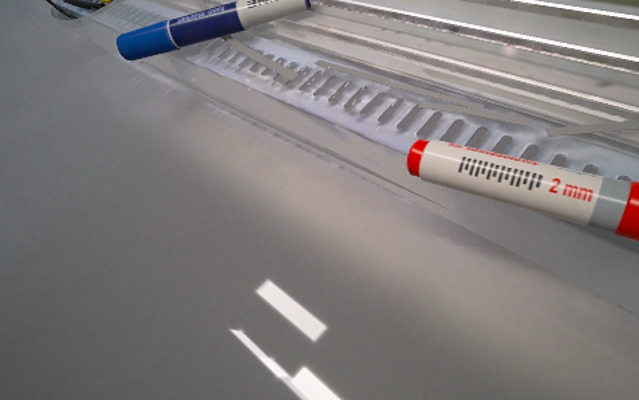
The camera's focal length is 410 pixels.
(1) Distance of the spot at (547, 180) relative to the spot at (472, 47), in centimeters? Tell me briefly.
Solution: Roughly 10.4 centimeters in a straight line.
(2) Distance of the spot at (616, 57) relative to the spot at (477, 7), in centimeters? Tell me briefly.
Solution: Roughly 7.8 centimeters in a straight line.
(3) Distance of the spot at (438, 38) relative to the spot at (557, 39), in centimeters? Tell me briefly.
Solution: Roughly 5.7 centimeters in a straight line.
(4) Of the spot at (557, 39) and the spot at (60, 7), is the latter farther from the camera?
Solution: Yes.
